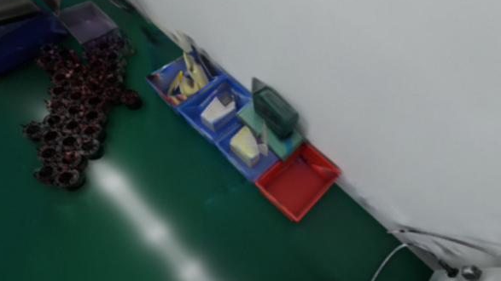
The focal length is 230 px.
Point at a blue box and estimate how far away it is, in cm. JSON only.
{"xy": [12, 25], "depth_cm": 63.7}
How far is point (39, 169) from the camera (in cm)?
53.0
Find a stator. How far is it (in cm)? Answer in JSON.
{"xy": [62, 143], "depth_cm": 56.3}
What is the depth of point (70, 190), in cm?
53.7
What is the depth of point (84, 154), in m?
0.558
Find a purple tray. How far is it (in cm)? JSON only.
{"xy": [92, 18], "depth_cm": 79.9}
